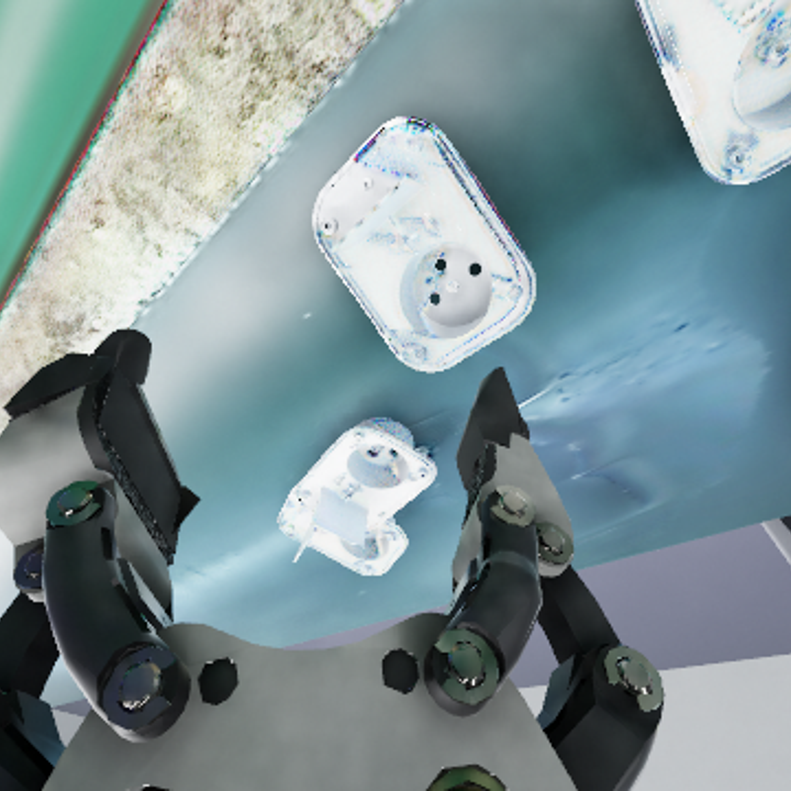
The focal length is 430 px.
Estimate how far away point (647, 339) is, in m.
0.188
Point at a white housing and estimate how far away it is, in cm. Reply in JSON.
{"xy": [387, 234], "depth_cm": 15.4}
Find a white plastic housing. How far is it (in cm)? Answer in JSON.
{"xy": [361, 484], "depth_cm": 24.0}
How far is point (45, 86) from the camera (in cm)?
14.6
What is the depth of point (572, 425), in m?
0.226
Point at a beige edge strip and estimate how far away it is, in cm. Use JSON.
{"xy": [165, 161], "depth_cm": 15.4}
